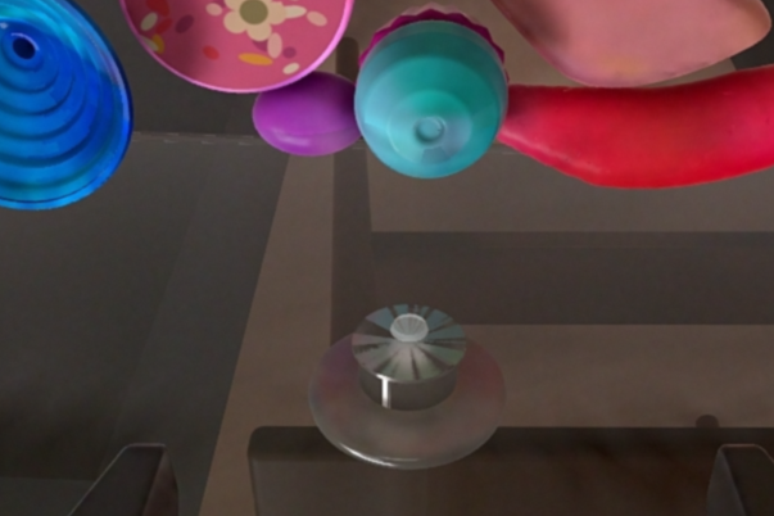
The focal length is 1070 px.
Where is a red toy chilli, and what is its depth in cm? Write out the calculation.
Location: (662, 123)
Edges: (710, 78), (723, 179)
Size in pixels = √((723 − 710)² + (179 − 78)²) = 102 px
Actual size ≈ 2.2 cm
Depth = focal length × actual size ÷ size in pixels = 1070 × 2.2 ÷ 102 = 23.1 cm
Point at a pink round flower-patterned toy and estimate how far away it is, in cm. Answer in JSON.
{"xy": [257, 10], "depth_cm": 21.8}
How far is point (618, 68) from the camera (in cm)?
22.4
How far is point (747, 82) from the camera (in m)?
0.225
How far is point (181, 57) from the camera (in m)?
0.224
